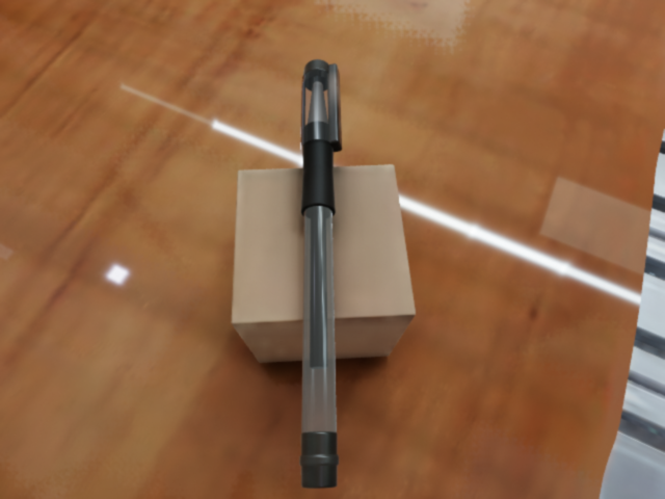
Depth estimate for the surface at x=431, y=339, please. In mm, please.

199 mm.

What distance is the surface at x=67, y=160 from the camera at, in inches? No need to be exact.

9 in.

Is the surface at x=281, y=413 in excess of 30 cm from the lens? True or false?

False.

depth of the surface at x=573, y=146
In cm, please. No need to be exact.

25 cm.

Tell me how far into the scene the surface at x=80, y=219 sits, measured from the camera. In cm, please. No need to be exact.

22 cm.

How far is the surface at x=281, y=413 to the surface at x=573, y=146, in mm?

214 mm.

